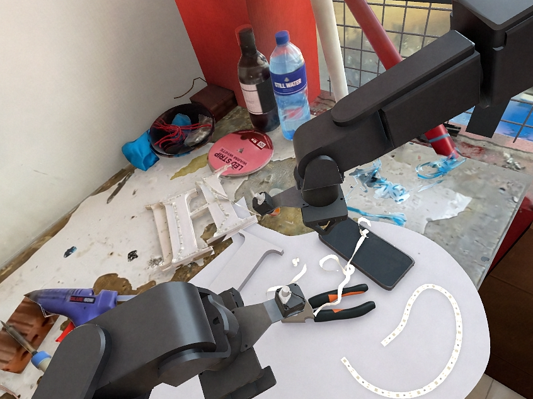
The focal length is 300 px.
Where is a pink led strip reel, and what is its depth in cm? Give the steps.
Position in the image: (257, 146)
Edges: (207, 165), (272, 143)
Size in pixels = √((272 - 207)² + (165 - 143)²) = 69 px
Actual size ≈ 17.9 cm
Depth = focal length · actual size / size in pixels = 300 · 17.9 / 69 = 77.8 cm
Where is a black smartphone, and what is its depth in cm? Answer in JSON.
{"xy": [393, 263], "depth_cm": 53.4}
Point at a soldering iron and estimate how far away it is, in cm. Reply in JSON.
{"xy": [41, 357], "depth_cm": 54.0}
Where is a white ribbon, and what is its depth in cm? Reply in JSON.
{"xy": [348, 275], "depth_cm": 53.4}
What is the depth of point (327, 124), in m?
0.366
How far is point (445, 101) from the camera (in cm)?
33.0
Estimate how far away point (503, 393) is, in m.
1.208
